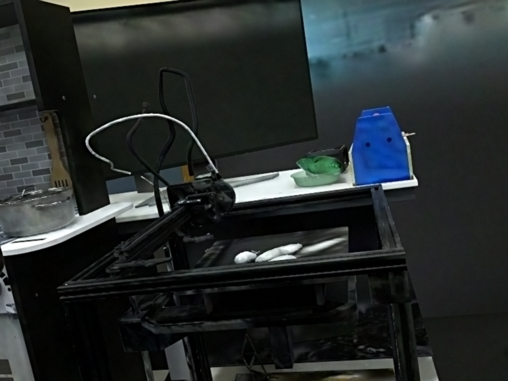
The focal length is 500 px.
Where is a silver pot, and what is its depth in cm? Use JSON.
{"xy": [10, 217], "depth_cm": 76.1}
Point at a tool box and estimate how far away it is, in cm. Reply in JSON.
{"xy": [385, 161], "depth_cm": 93.6}
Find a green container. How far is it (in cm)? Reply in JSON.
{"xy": [325, 172], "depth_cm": 101.7}
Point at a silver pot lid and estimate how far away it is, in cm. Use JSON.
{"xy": [34, 195], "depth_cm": 78.7}
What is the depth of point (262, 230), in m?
1.192
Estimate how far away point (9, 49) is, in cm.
95.3
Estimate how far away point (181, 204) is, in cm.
84.4
